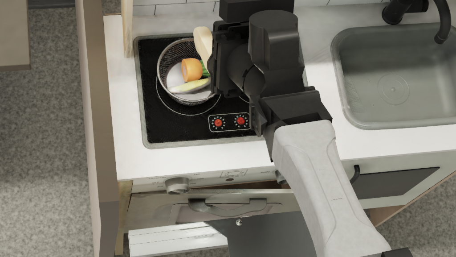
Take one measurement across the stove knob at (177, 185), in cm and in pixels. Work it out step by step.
Actual size ≈ 3.7 cm
Edges: (166, 187), (188, 184)
Apparent size = √((188 − 166)² + (187 − 184)²) = 22 px
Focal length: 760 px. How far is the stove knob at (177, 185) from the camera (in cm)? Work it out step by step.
Distance from the camera = focal length × actual size / apparent size = 760 × 3.7 / 22 = 127.8 cm
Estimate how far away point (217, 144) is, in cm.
119.7
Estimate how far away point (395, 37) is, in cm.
132.5
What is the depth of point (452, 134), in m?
1.259
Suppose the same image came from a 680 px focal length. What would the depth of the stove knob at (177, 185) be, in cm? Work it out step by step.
Distance from the camera = focal length × actual size / apparent size = 680 × 3.7 / 22 = 114.4 cm
